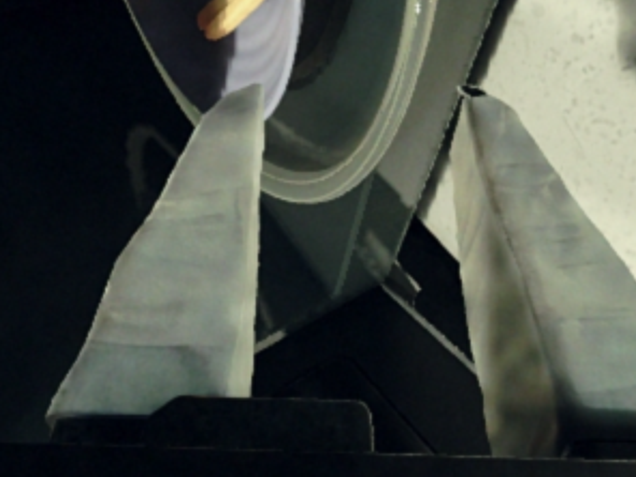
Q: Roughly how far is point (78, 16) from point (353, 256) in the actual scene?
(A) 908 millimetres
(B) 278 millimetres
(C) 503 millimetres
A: (B)
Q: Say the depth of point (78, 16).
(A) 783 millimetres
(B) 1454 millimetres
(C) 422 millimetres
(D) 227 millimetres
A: (C)
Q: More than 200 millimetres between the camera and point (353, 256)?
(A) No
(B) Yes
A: (B)
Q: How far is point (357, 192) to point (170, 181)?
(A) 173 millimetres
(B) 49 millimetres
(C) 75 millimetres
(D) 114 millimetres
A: (A)
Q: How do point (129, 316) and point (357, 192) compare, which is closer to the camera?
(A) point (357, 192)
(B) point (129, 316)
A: (B)
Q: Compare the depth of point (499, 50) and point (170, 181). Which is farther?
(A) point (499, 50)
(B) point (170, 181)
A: (A)
